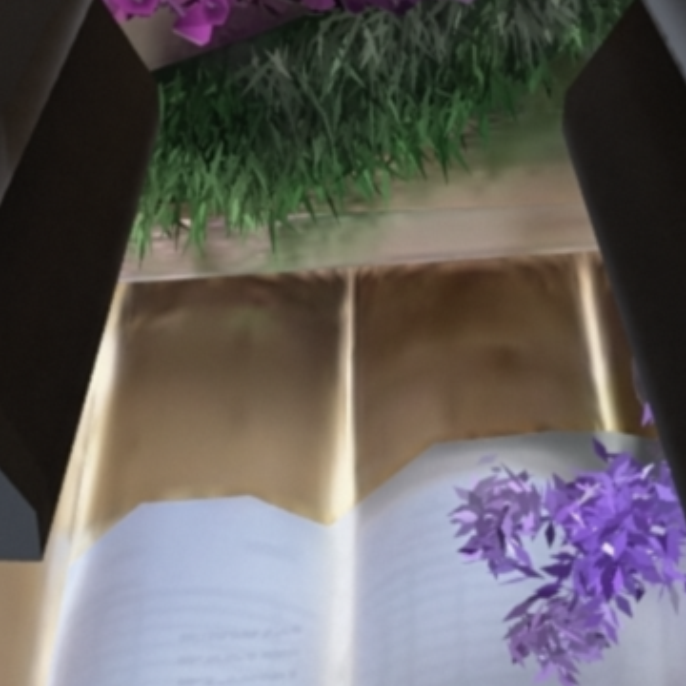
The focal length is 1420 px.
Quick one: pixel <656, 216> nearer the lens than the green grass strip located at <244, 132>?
yes
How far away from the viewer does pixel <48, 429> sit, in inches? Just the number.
2.7
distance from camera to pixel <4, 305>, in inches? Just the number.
2.8
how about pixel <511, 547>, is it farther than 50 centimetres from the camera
no
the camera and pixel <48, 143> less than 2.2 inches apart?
no
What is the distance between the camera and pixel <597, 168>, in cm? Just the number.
9.8
